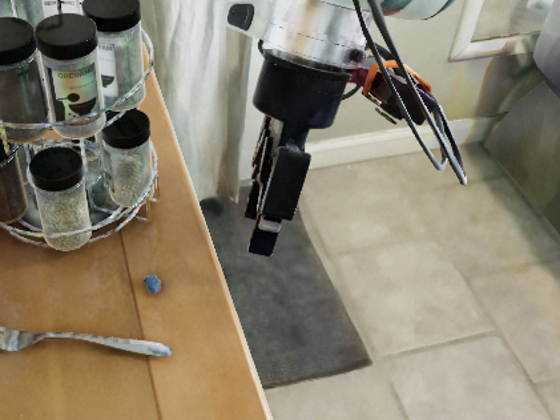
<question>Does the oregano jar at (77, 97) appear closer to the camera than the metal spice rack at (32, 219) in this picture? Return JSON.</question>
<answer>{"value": true}</answer>
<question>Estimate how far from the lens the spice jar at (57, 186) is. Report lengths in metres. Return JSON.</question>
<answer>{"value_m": 0.59}</answer>
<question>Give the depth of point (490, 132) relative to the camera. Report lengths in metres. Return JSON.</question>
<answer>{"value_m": 2.23}</answer>
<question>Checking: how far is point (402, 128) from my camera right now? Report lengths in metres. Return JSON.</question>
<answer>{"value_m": 2.12}</answer>
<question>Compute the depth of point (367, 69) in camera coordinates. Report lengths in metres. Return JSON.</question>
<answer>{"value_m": 0.62}</answer>
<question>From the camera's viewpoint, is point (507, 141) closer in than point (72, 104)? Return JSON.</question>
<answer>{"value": false}</answer>
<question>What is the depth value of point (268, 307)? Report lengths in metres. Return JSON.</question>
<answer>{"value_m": 1.74}</answer>
